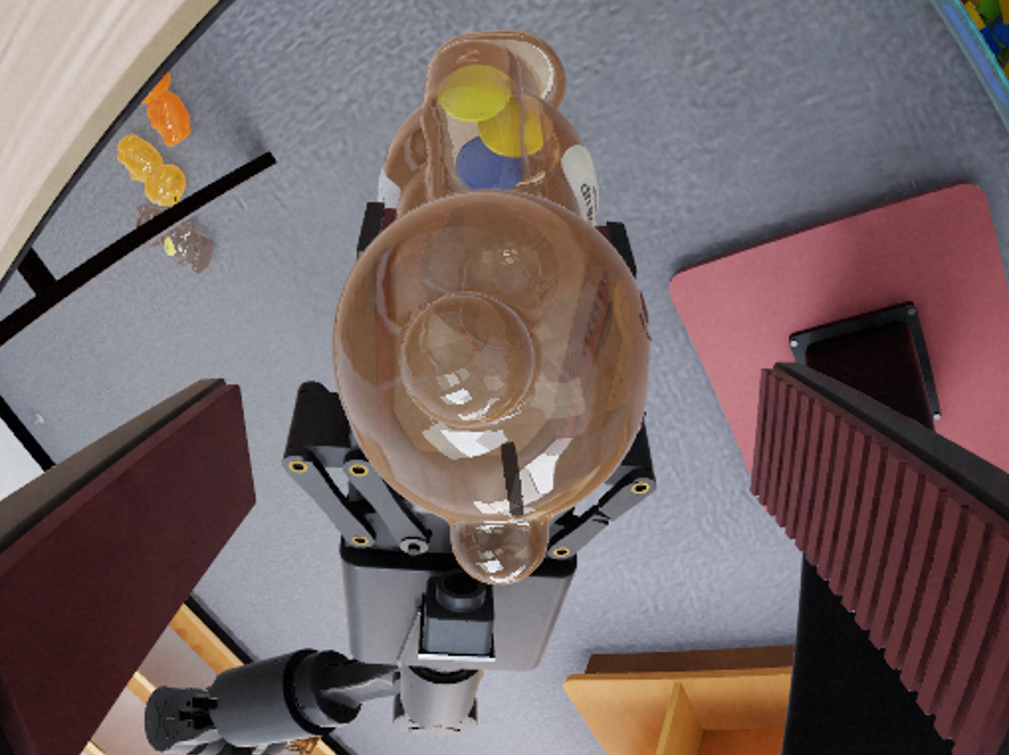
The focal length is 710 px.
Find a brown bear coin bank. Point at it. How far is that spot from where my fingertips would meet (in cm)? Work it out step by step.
Where the fingertips would meet: at (501, 413), depth ≈ 12.4 cm
Brown bear coin bank: at (548, 341), depth ≈ 12.5 cm
Forward = object depth - fingertip depth = 12.5 - 12.4 = 0.1 cm
Right of the fingertips ≈ 0.9 cm
Down from the fingertips ≈ -1.3 cm
Distance = √(forward² + right² + down²) = √(0.1² + 0.9² + (-1.3)²) = 1.6 cm
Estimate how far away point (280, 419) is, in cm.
152.5
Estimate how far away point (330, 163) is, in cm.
105.5
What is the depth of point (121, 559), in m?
0.07
